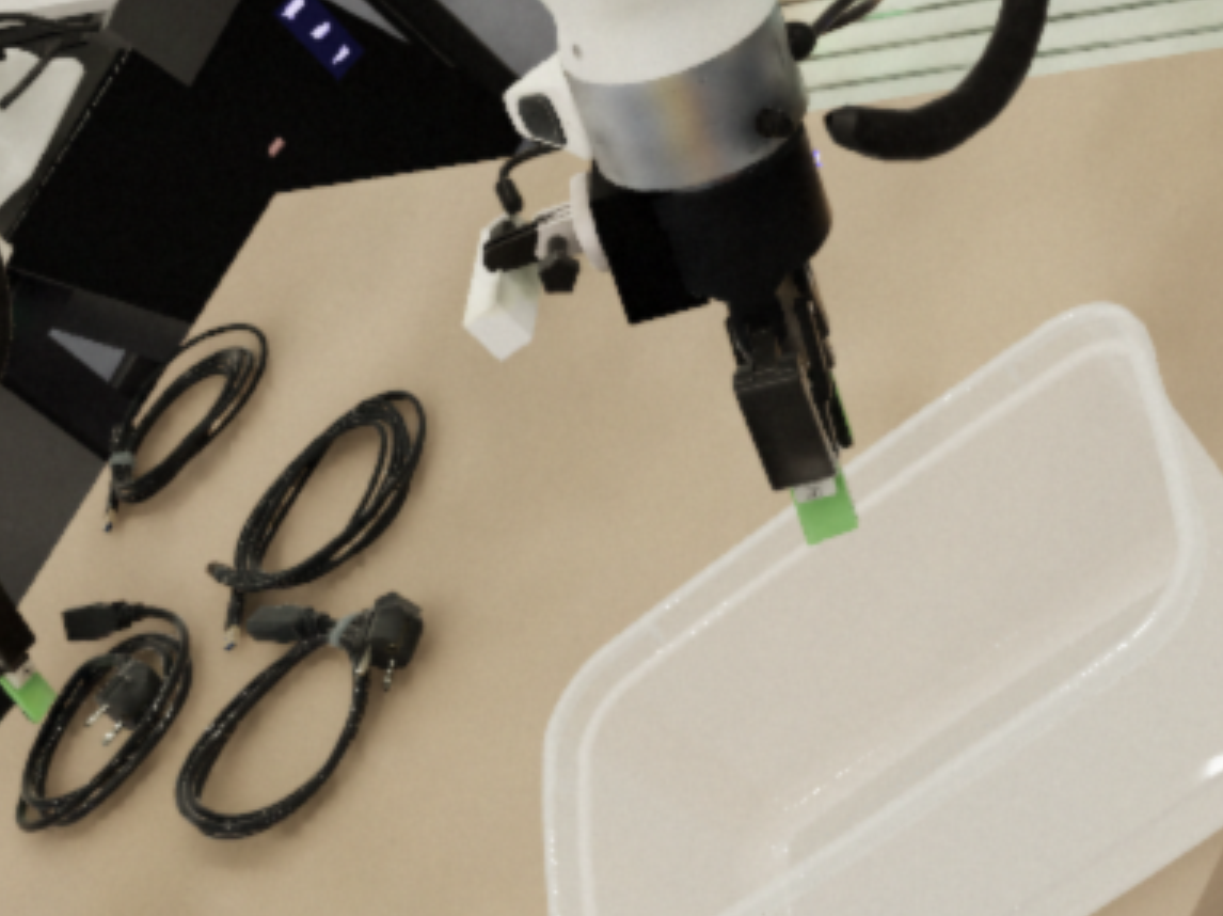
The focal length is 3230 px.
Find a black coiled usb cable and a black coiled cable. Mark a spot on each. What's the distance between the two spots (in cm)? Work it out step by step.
Black coiled usb cable: at (180, 456), depth ≈ 215.2 cm
Black coiled cable: at (379, 642), depth ≈ 179.9 cm
Offset across the image ≈ 22.9 cm
Depth offset = 215.2 - 179.9 = 35.3 cm
Distance = √(offset across the image² + depth offset²) = √(22.9² + 35.3²) = 42.1 cm
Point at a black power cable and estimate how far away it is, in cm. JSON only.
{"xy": [145, 709], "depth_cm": 197.6}
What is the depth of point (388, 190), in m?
2.207
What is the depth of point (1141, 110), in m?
1.618
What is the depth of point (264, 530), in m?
2.013
